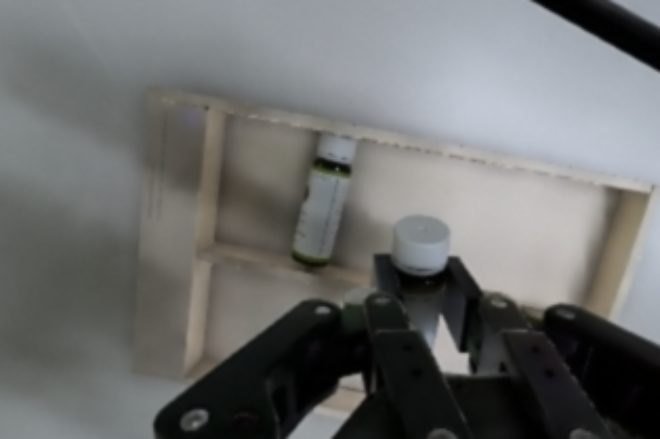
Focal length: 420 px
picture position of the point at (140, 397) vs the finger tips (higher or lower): lower
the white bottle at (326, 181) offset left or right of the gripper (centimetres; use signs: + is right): -3.8
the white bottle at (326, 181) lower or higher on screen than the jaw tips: higher
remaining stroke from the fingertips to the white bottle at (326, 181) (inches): 3.1
